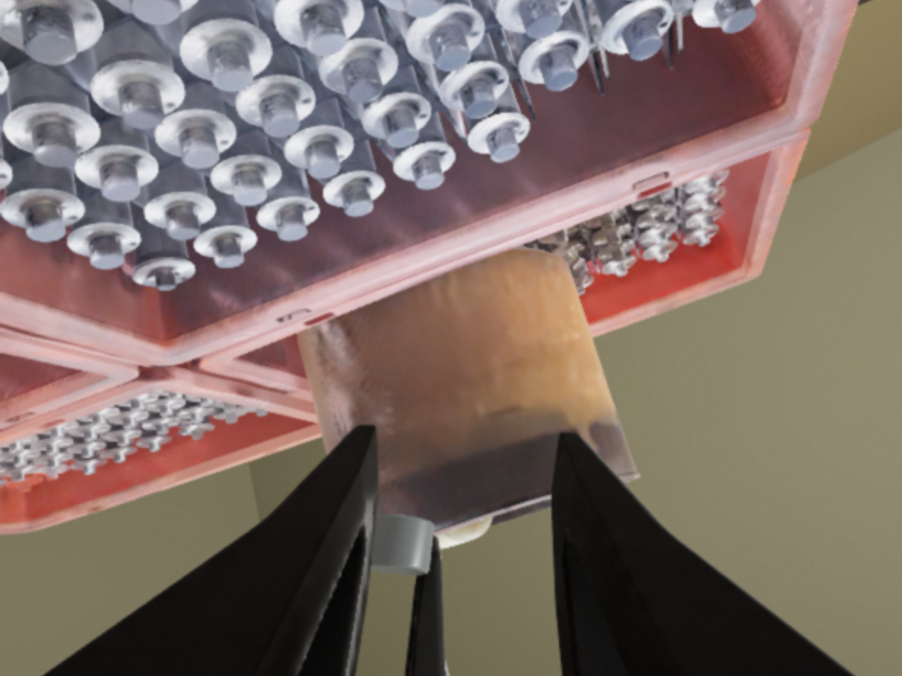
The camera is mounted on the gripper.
Along the tool's pointing axis, how far past the tip is the surface at 151,232?
289 mm
is the surface at 113,47 on the gripper's right side
no
Exercise: find the lateral displacement from the fingertips to the surface at 151,232.
left by 179 mm
Tell me the along-axis distance from the gripper's tips to the surface at 113,47.
201 mm
